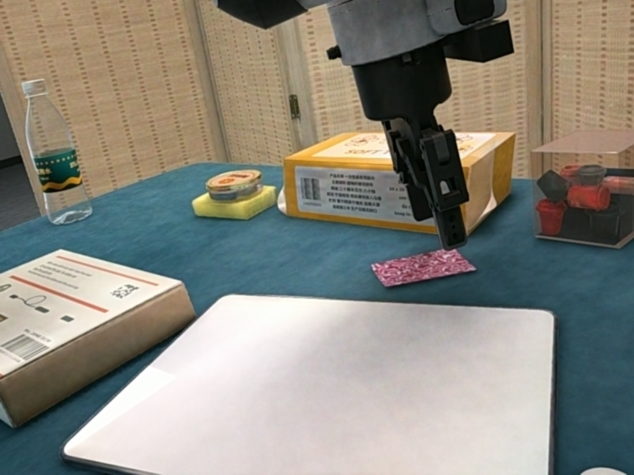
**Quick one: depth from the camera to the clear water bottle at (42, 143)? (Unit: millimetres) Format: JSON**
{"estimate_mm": 832}

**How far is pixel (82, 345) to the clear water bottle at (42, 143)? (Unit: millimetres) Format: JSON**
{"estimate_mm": 497}

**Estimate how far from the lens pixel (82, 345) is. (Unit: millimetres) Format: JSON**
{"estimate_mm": 436}

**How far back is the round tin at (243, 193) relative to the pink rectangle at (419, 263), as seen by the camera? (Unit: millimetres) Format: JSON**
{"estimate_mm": 220}

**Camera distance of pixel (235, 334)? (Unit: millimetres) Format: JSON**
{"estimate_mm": 478}

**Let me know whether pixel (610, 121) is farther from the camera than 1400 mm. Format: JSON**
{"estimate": false}

